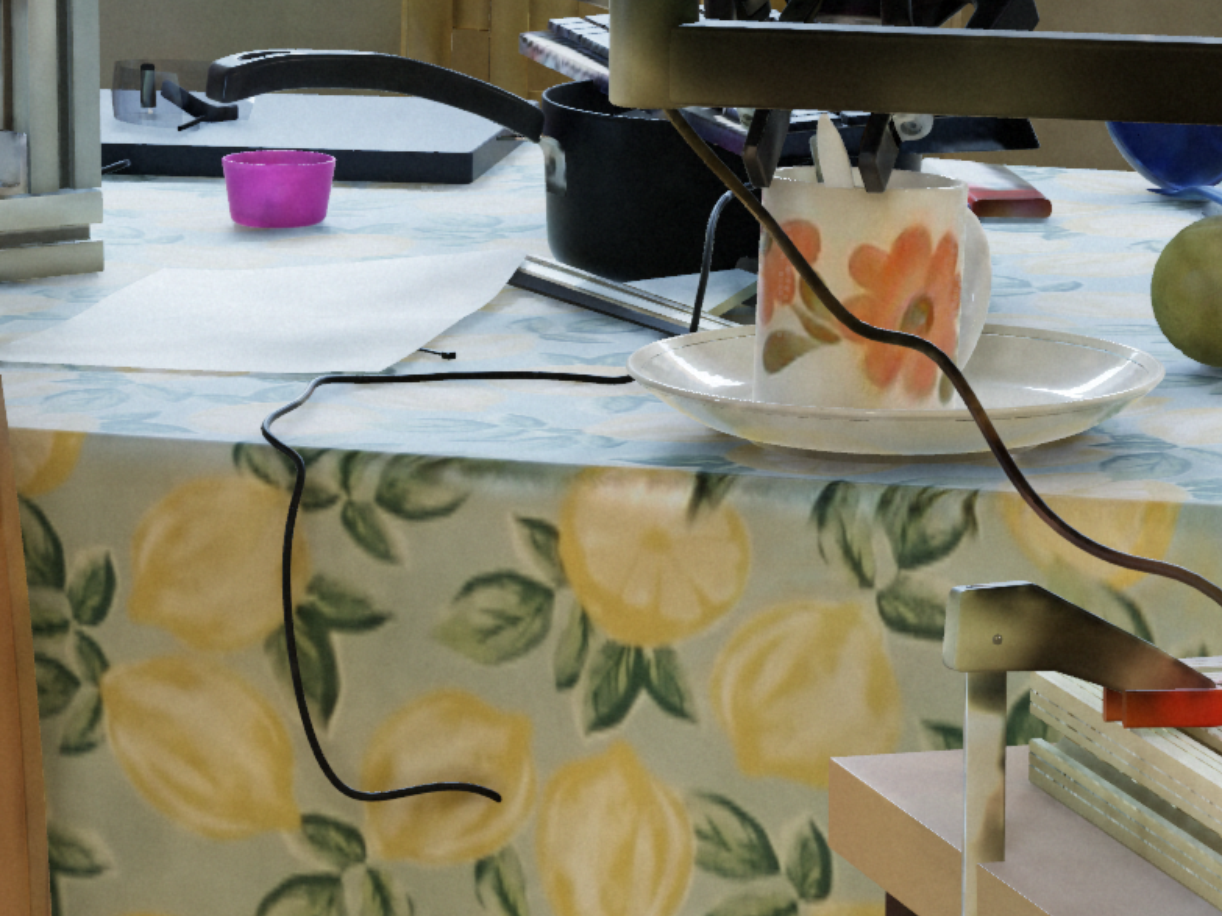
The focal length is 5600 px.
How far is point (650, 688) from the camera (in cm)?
222.0
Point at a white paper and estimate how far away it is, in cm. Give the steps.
Location: (322, 320)
Edges: (37, 333), (480, 307)
Size in the image = sqrt((480 - 37)^2 + (333 - 307)^2) = 444 px
Physical size ≈ 20.5 cm
Distance from the camera = focal length * physical size / size in the image = 5600 * 20.5 / 444 = 258.6 cm
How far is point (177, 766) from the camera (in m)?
2.284
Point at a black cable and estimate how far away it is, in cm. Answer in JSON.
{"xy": [314, 742], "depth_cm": 222.1}
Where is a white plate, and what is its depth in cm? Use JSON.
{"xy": [905, 436], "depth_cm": 218.5}
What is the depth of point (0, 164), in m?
2.662
